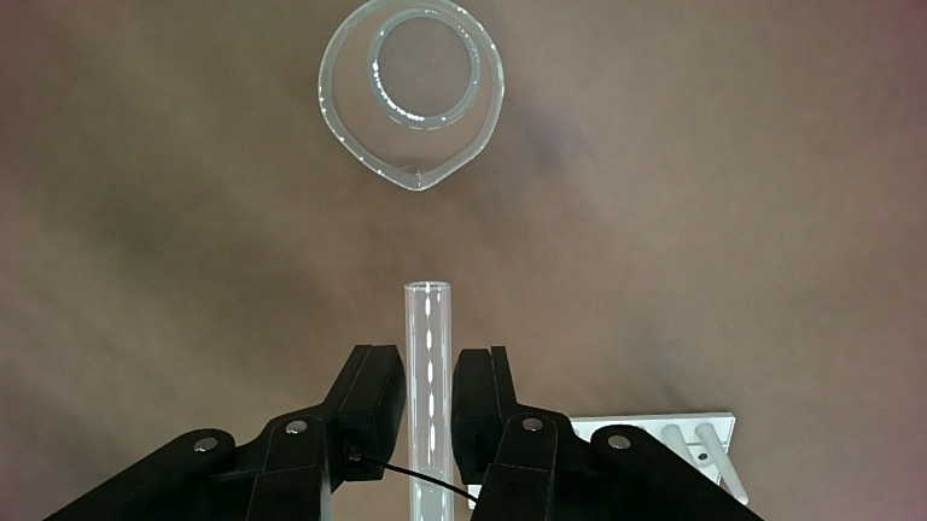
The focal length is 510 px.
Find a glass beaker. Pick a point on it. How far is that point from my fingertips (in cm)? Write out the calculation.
Where the fingertips would meet: at (431, 373), depth: about 17.4 cm
Glass beaker: at (403, 98), depth: about 30.6 cm
Ahead = object depth - fingertip depth = 30.6 - 17.4 = 13.2 cm
Right of the fingertips: about -2.5 cm
Down from the fingertips: about -13.7 cm
Straight-line distance = sqrt(ahead^2 + right^2 + down^2) = sqrt(13.2^2 + (-2.5)^2 + (-13.7)^2) = 19.2 cm
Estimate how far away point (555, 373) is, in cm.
40.2
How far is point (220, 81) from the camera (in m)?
0.302
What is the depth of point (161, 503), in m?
0.097
